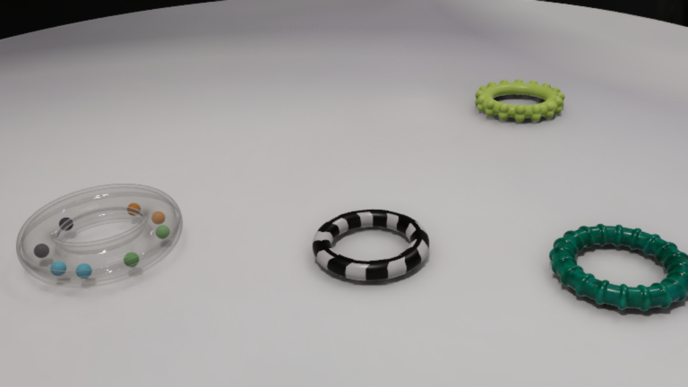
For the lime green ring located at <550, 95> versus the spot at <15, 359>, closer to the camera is the spot at <15, 359>.
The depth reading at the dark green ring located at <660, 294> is 0.29 m.
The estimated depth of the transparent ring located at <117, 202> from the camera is 0.37 m.
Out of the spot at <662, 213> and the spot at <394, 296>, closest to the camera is the spot at <394, 296>.
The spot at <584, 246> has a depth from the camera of 0.34 m.
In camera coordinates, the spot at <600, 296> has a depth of 0.29 m.
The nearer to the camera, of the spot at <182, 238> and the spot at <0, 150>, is the spot at <182, 238>.
